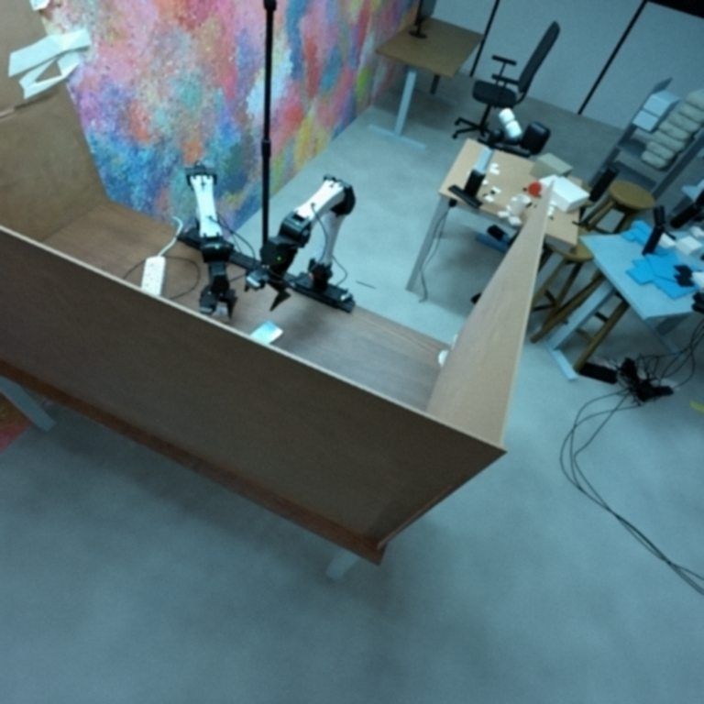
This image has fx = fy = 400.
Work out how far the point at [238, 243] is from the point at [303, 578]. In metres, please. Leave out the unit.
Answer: 2.18
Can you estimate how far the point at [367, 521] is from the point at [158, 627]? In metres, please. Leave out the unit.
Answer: 1.15
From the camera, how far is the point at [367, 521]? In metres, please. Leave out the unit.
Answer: 0.97
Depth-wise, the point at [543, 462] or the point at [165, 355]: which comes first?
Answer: point at [165, 355]
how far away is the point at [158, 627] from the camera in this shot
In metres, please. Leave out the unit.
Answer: 1.52
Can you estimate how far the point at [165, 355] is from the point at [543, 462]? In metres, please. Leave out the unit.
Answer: 2.16
